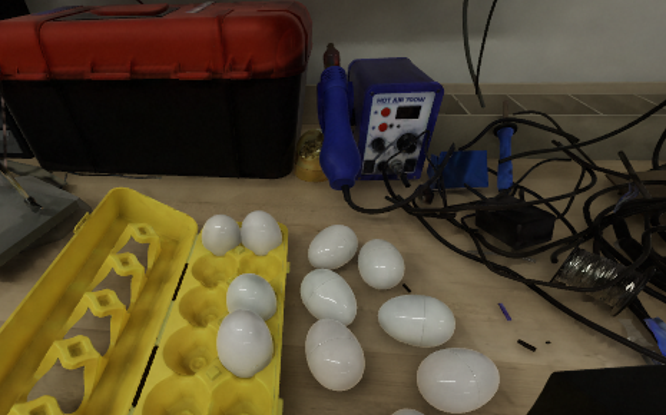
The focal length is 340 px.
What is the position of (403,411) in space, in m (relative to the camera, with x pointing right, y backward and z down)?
(0.045, -0.226, 0.142)

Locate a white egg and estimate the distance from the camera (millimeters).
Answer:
[249,352], 229 millimeters

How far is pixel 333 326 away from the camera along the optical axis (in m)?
0.266

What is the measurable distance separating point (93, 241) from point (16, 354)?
5.07 inches

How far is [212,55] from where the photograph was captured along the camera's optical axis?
1.430 feet

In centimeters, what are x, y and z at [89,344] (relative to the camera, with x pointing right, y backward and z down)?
(-18.4, -21.0, 10.3)

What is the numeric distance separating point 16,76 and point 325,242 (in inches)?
19.14

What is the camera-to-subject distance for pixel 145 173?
52.4 cm

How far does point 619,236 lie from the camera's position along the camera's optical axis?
0.447m

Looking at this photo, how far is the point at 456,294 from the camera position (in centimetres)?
37.0

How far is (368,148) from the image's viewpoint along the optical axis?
1.697 ft

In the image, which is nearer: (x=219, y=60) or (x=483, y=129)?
(x=219, y=60)

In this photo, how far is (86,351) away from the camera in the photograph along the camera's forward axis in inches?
8.10

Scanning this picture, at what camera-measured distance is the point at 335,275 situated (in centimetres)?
31.5

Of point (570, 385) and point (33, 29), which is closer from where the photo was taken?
point (570, 385)

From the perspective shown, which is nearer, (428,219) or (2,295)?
(2,295)

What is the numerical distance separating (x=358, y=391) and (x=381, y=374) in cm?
2.7

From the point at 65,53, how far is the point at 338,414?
0.545 meters
